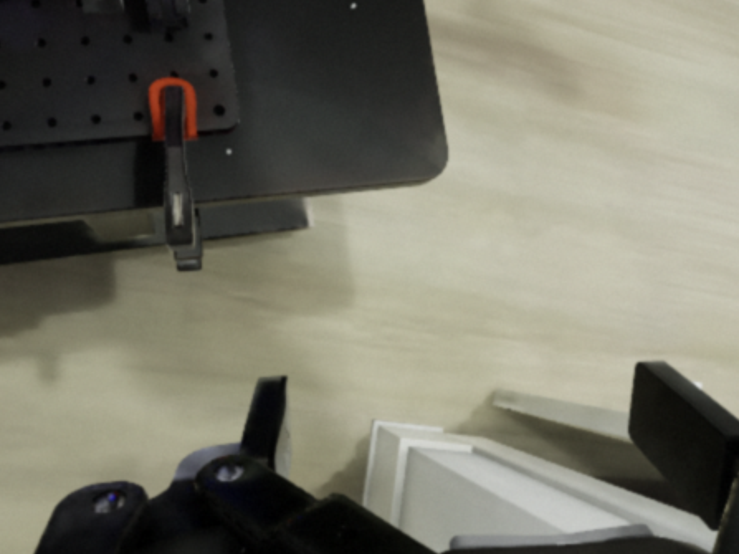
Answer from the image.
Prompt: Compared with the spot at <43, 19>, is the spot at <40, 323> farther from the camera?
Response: Yes

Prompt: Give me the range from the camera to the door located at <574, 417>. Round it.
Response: Roughly 0.99 m.

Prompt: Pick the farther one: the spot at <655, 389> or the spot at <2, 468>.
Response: The spot at <2, 468>.

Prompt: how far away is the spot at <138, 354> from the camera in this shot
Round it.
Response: That's 1.09 m.

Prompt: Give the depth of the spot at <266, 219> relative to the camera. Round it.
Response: The camera is 1.07 m from the spot at <266, 219>.

